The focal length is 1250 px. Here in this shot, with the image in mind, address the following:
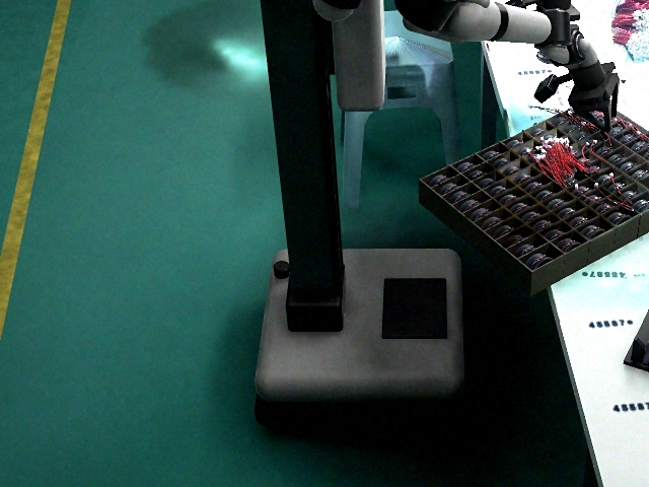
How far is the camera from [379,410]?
2839mm

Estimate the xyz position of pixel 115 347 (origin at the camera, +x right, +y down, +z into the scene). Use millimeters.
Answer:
(-534, 265, 3191)

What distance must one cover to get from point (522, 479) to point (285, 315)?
0.664 metres

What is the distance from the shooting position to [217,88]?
13.287 ft

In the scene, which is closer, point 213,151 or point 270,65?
point 270,65

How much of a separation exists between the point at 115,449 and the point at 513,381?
96.3 centimetres

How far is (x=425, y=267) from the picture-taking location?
3054mm

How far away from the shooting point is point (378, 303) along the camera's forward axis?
2.968m

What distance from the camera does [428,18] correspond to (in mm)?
1950

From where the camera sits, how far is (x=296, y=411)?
285.6 cm

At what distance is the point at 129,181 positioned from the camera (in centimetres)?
371.0

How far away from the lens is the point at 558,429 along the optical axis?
2901mm

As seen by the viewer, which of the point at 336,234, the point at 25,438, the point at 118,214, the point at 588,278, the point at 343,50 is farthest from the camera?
the point at 118,214

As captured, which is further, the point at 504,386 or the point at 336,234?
the point at 504,386

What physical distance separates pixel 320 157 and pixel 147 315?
885 millimetres

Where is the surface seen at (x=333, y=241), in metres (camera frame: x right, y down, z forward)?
(0.019, -0.003, 2.772)

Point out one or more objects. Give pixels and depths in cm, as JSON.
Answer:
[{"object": "brown grid tray", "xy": [431, 196], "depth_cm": 235.1}]

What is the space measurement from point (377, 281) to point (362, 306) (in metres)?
0.094
